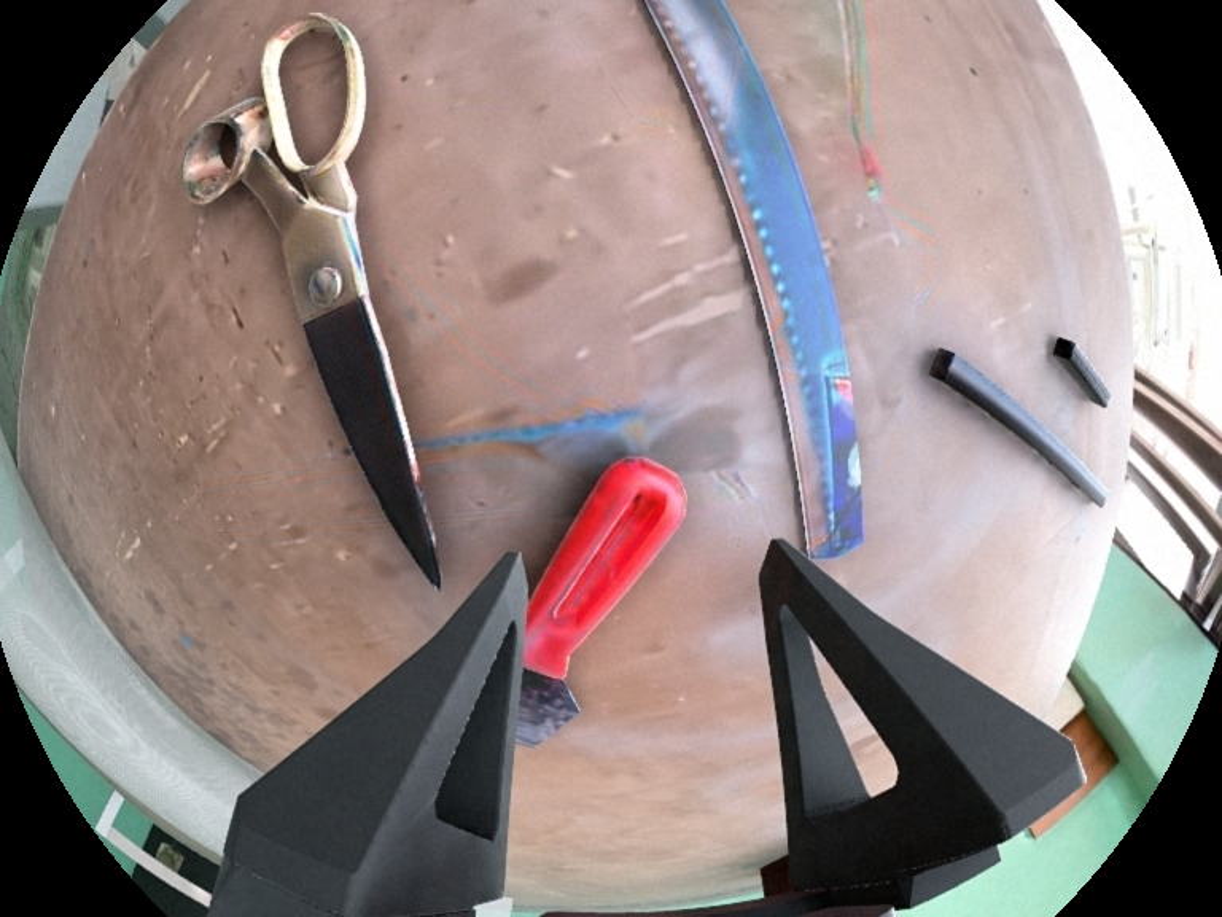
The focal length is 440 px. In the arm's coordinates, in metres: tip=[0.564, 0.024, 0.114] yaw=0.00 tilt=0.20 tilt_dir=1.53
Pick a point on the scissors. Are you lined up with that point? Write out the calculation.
Scissors: pixel (342, 371)
Going straight down, the gripper lands at: (636, 491)
Offset right in the image ≈ -0.090 m
Offset up in the image ≈ 0.039 m
Image right, in the arm's axes = (cos(yaw), sin(yaw)) = (cos(0.00), sin(0.00)) = (1.000, 0.000)
Image up, in the arm's axes = (-sin(yaw), cos(yaw)) = (0.000, 1.000)
Move = offset right × image right + offset up × image up = -0.090 × (1.000, 0.000) + 0.039 × (0.000, 1.000) = (-0.090, 0.039) m
Goal = tip + move = (0.564, 0.024) + (-0.090, 0.039) = (0.474, 0.063) m
Distance to move = √((-0.090)² + 0.039²) = 0.098 m
Lined up (within 0.02 m)? 0.098 ≥ 0.02, so no
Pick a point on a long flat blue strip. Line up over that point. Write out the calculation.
Long flat blue strip: pixel (821, 425)
Going straight down, the gripper lands at: (636, 491)
Offset right in the image ≈ 0.064 m
Offset up in the image ≈ 0.016 m
Image right, in the arm's axes = (cos(yaw), sin(yaw)) = (cos(0.00), sin(0.00)) = (1.000, 0.000)
Image up, in the arm's axes = (-sin(yaw), cos(yaw)) = (0.000, 1.000)
Move = offset right × image right + offset up × image up = 0.064 × (1.000, 0.000) + 0.016 × (0.000, 1.000) = (0.064, 0.016) m
Goal = tip + move = (0.564, 0.024) + (0.064, 0.016) = (0.628, 0.040) m
Distance to move = √(0.064² + 0.016²) = 0.066 m
Lined up already (within 0.02 m)? 0.066 ≥ 0.02, so no
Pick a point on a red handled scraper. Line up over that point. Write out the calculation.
Red handled scraper: pixel (584, 585)
Going straight down, the gripper lands at: (636, 491)
Offset right in the image ≈ -0.016 m
Offset up in the image ≈ -0.040 m
Image right, in the arm's axes = (cos(yaw), sin(yaw)) = (cos(0.00), sin(0.00)) = (1.000, 0.000)
Image up, in the arm's axes = (-sin(yaw), cos(yaw)) = (0.000, 1.000)
Move = offset right × image right + offset up × image up = -0.016 × (1.000, 0.000) + (-0.040) × (0.000, 1.000) = (-0.016, -0.040) m
Goal = tip + move = (0.564, 0.024) + (-0.016, -0.040) = (0.548, -0.016) m
Distance to move = √((-0.016)² + (-0.040)²) = 0.043 m
Lined up already (within 0.02 m)? 0.043 ≥ 0.02, so no
